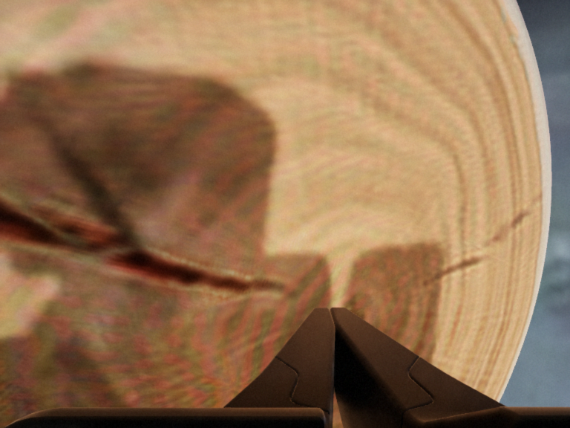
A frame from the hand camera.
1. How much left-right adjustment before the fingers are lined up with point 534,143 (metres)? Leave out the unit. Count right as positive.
0.096
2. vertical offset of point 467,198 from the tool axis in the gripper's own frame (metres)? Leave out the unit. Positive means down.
-0.025
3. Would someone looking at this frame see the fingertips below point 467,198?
Yes.
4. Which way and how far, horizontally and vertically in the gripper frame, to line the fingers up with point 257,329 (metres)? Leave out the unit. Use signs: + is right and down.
(-0.021, 0.011)
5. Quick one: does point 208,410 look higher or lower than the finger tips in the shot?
Lower.
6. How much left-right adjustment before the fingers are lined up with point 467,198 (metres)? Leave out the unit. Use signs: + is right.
0.061
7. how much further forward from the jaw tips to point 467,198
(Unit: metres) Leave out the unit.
0.057
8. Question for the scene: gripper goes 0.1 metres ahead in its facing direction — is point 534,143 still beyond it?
No.
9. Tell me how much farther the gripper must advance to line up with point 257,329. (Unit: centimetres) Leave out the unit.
1.7
